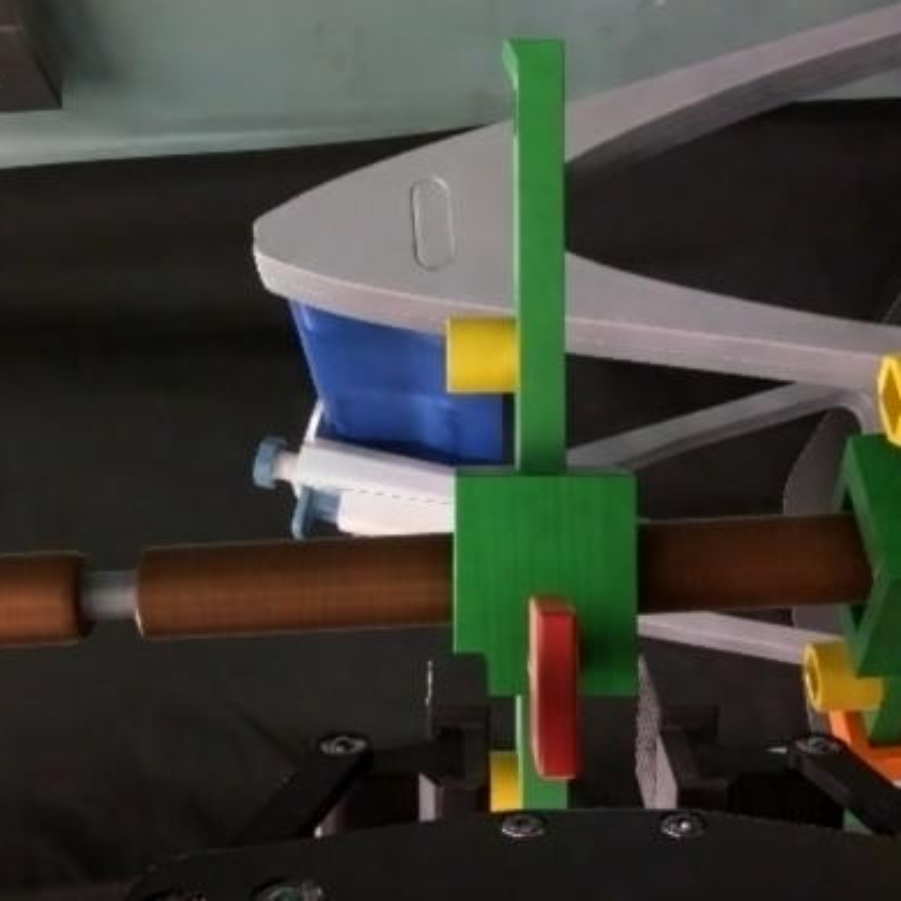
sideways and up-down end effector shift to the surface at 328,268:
Left 0.053 meters; up 0.045 meters.
